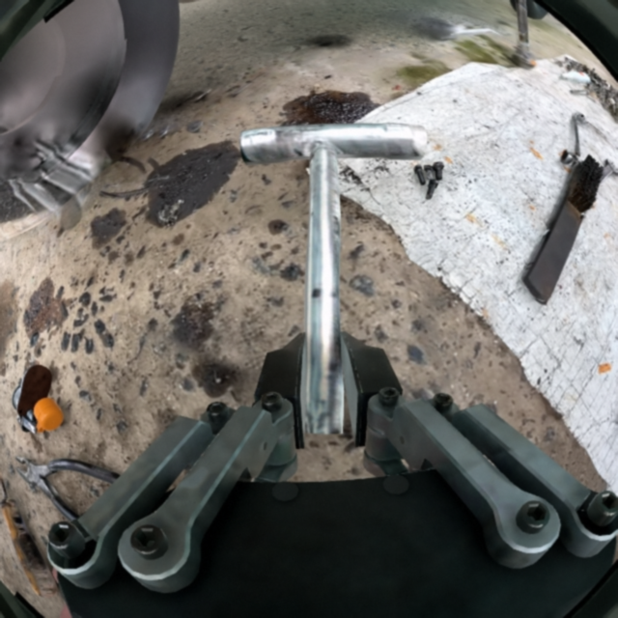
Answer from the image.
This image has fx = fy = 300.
Camera distance of the surface at (35, 482)? Use a full sentence.
The surface at (35, 482) is at a depth of 6.9in.

How far does the black handled pliers at (35, 475) sit from the wire brush at (580, 201)? Use a full sentence.
Taking depth into account, the wire brush at (580, 201) and the black handled pliers at (35, 475) are 24.3in apart.

Checking: how far is the wire brush at (580, 201) from my camera right now? Use a full sentence.
The picture puts the wire brush at (580, 201) at a depth of 8.4in.

Would you say the metal mechanical component at (36, 384) lies more than 15in from where the camera is?
no

If I'm looking through this camera, how far away is the black handled pliers at (35, 475)? Use a full sentence.
The black handled pliers at (35, 475) lie at roughly 7.0in from the camera.

Which one is less deep in the scene, the surface at (355, 444) or the surface at (415, 211)? Use a full sentence.
Of the surface at (355, 444) and the surface at (415, 211), the camera is closer to the surface at (355, 444).

